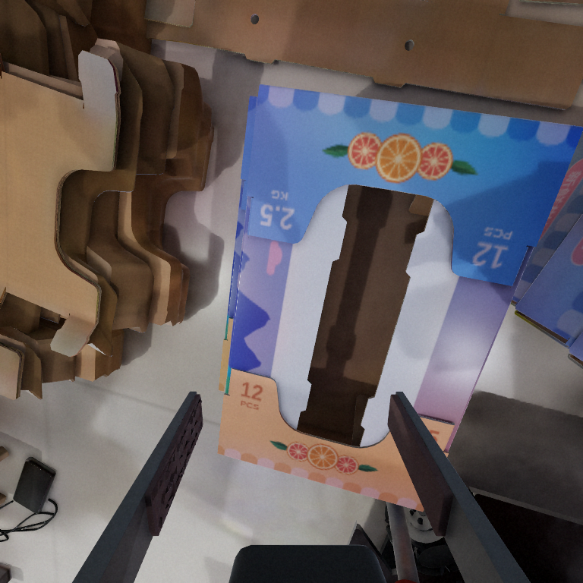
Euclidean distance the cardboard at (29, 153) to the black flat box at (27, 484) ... 83 cm
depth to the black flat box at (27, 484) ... 72 cm
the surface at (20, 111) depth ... 30 cm
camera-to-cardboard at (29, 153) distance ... 31 cm
